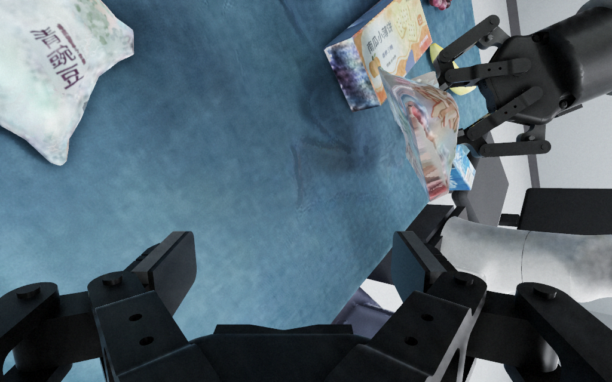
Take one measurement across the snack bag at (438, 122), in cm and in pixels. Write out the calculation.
Physical size: about 4.6 cm
Endpoints: (403, 134), (459, 116)
Size in pixels = sqrt((459 - 403)^2 + (134 - 116)^2) = 59 px
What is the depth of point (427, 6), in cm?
65.5
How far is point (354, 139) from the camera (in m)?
0.502
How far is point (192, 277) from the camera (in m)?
0.137
